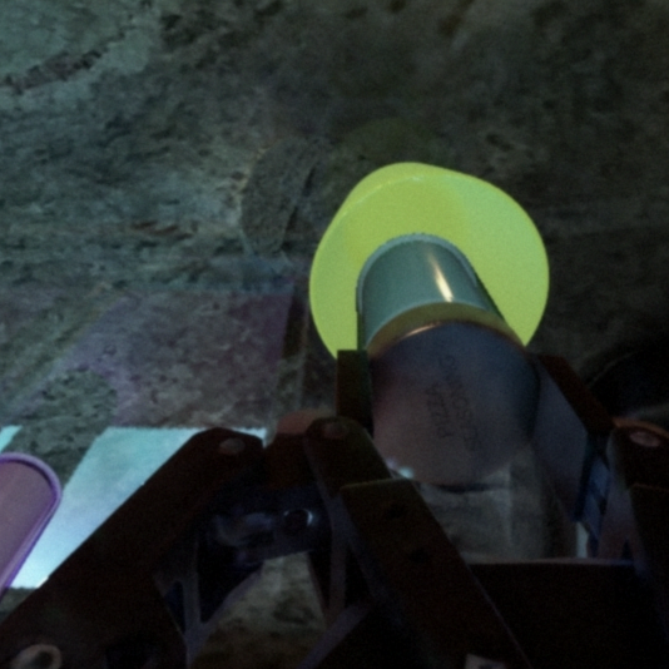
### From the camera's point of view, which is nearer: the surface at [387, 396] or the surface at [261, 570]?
the surface at [261, 570]

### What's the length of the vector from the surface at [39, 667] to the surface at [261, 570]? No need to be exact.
about 5 cm

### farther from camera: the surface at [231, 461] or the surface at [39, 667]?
the surface at [231, 461]

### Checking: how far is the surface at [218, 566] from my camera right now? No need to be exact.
about 12 cm

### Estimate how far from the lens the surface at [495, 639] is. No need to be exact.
about 8 cm

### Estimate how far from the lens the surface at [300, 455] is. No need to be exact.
about 13 cm

